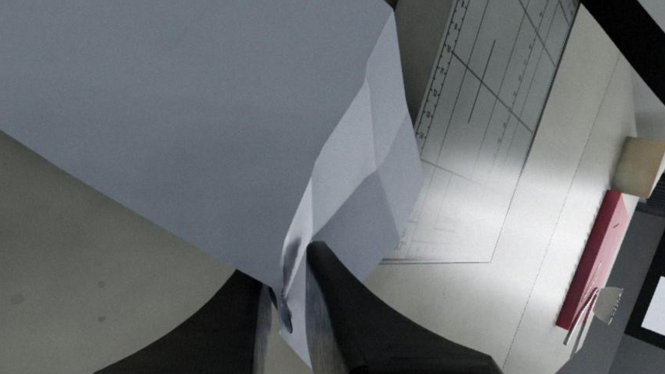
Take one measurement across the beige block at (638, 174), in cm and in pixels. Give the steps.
Physical span ≈ 13.0 cm
Endpoints: (632, 195), (649, 139)
Span in pixels = √((649 - 632)² + (195 - 139)²) = 59 px
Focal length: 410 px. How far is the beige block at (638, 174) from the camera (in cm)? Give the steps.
Depth = focal length × physical span / span in pixels = 410 × 13.0 / 59 = 90.3 cm
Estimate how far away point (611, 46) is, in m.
0.558
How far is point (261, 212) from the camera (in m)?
0.089
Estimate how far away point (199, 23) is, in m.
0.095
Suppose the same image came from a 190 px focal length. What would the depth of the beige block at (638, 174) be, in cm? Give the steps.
Depth = focal length × physical span / span in pixels = 190 × 13.0 / 59 = 41.9 cm
